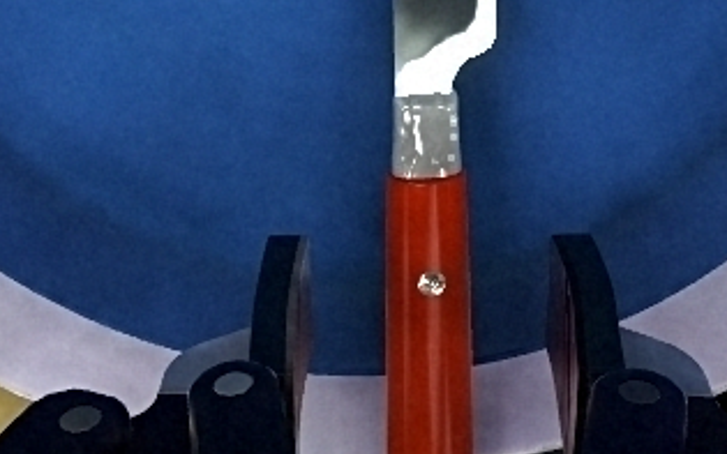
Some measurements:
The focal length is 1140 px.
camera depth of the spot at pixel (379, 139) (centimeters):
21.5
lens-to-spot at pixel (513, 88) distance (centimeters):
20.8
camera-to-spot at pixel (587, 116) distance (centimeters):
21.1
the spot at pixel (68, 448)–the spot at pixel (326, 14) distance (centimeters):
9.1
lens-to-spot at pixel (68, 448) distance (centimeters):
14.1
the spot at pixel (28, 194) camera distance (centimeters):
21.7
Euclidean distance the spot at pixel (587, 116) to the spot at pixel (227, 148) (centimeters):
6.8
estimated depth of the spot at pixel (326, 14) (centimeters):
19.9
